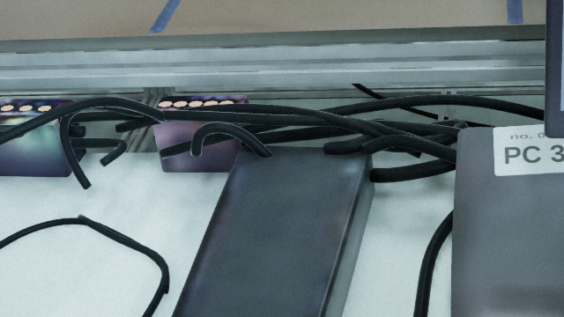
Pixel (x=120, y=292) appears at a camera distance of 24 in.
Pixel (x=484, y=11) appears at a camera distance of 27 in.
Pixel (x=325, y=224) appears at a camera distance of 23 in.
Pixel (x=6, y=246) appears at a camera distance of 26 in.
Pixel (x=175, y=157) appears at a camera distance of 28 in.
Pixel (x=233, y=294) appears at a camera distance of 21 in.
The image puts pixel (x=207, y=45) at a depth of 28 in.
